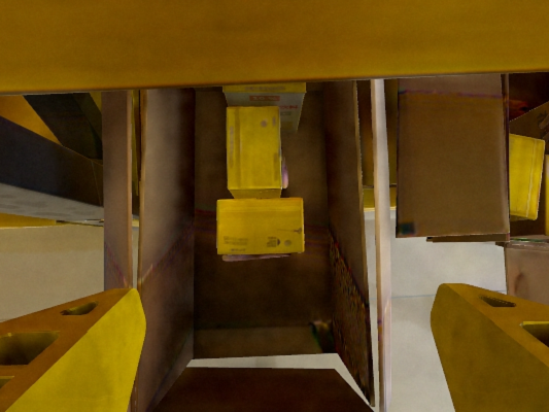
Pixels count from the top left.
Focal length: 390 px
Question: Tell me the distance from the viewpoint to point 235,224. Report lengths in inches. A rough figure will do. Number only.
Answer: 11

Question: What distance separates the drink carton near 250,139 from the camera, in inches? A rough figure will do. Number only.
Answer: 11

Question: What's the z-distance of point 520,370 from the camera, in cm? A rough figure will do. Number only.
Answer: 6

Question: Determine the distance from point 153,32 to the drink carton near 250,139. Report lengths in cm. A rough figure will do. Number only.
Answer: 22

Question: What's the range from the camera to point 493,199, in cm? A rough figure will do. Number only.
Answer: 25

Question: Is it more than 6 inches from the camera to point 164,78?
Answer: No.

